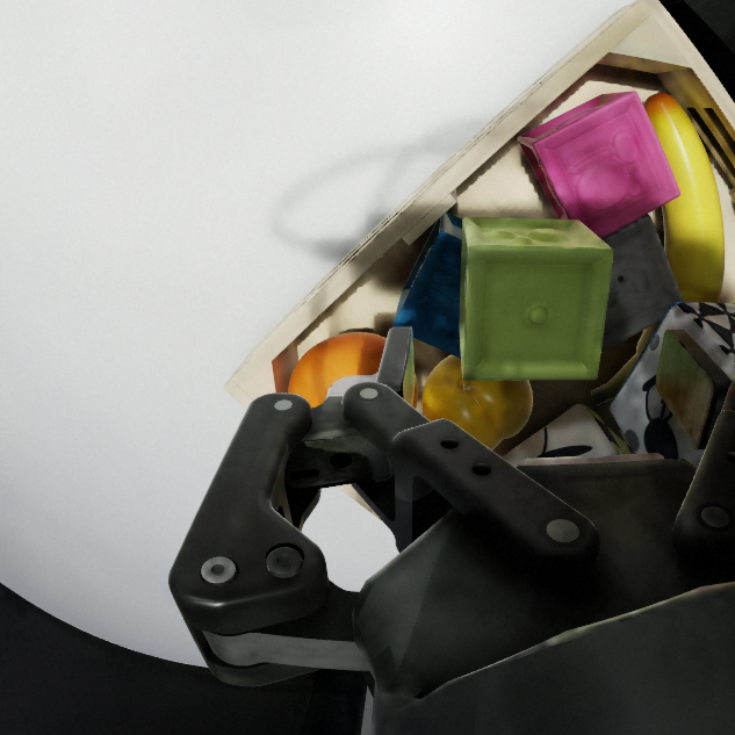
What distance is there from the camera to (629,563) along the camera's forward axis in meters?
0.07

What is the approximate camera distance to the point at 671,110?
20.8 centimetres

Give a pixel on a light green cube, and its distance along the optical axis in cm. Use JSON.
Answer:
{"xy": [525, 272], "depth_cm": 18.3}

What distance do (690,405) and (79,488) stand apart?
48.6 centimetres

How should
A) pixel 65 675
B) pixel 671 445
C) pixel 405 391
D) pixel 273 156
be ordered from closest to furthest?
pixel 405 391, pixel 671 445, pixel 273 156, pixel 65 675

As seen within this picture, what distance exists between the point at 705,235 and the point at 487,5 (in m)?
0.17

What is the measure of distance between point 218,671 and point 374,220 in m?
0.25

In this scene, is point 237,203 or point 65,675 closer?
point 237,203

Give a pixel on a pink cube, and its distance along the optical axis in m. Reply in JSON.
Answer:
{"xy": [607, 180], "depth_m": 0.207}

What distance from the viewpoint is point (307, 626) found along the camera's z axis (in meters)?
0.07

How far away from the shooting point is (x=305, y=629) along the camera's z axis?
7.3 cm

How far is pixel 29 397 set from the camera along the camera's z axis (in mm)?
398

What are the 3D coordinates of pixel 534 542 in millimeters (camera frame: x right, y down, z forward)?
(23, 25, 70)

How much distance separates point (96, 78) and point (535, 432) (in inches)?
14.42

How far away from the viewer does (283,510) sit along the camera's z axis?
9.9 cm

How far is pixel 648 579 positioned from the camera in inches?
2.64

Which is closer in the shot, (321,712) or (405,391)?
(405,391)

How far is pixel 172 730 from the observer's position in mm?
845

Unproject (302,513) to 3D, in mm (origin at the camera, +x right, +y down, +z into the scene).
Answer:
(-15, 33, 115)
